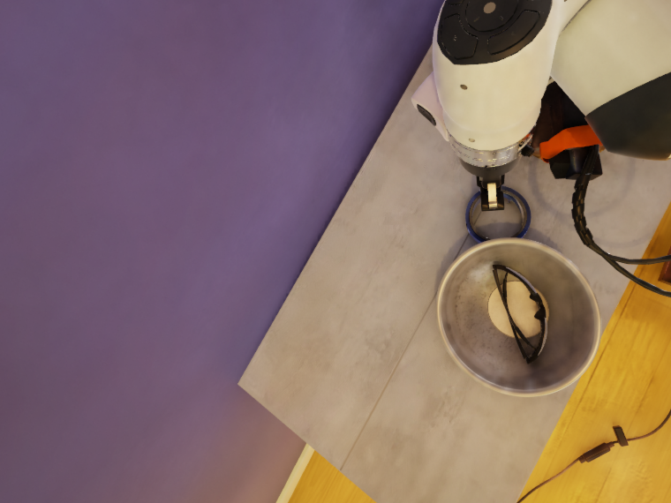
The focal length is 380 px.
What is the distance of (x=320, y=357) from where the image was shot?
2.119 ft

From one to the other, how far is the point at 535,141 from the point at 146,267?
0.414 meters

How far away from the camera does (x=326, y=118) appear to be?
531 millimetres

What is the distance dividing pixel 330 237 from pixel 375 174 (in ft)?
0.455

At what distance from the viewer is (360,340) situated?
0.625 m

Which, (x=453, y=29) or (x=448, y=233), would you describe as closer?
(x=453, y=29)

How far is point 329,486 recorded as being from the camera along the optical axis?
1.382 meters

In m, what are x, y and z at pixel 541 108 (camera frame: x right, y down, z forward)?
(0.212, -0.147, 0.357)

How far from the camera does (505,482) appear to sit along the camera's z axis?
52.4cm

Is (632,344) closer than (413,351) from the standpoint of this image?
No

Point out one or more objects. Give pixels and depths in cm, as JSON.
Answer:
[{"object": "black sunglasses", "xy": [538, 315], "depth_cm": 49.2}]

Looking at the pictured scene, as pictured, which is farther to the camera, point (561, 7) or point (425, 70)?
point (425, 70)

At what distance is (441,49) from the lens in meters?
0.240

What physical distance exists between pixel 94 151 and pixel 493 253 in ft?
1.552

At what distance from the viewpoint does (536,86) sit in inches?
9.68

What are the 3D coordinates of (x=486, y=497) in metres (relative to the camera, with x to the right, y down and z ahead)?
(0.210, 0.333, 0.531)

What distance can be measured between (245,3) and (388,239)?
0.401m

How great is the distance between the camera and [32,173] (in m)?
0.274
